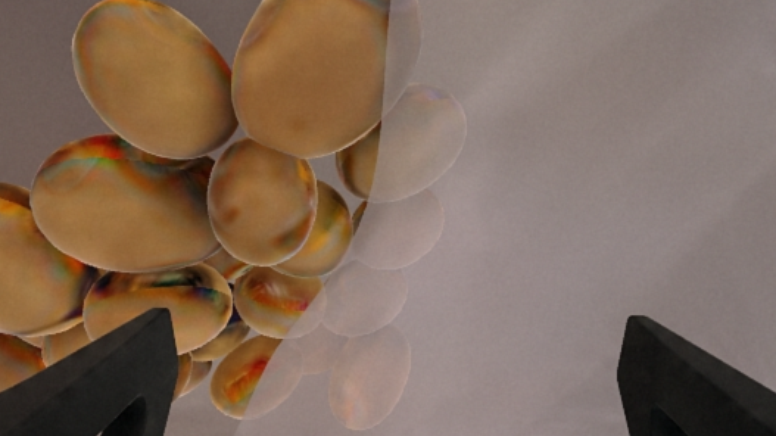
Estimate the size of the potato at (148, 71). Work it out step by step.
Physical size ≈ 6.3 cm
Edges: (88, 11), (222, 145)
Apparent size = √((222 − 88)² + (145 − 11)²) = 190 px
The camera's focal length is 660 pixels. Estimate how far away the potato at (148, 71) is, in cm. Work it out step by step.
Depth = focal length × physical size ÷ apparent size = 660 × 6.3 ÷ 190 = 21.9 cm
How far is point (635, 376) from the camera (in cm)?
10.7
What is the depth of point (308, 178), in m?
0.23
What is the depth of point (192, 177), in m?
0.25
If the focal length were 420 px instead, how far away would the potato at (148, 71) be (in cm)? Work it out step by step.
Depth = focal length × physical size ÷ apparent size = 420 × 6.3 ÷ 190 = 13.9 cm
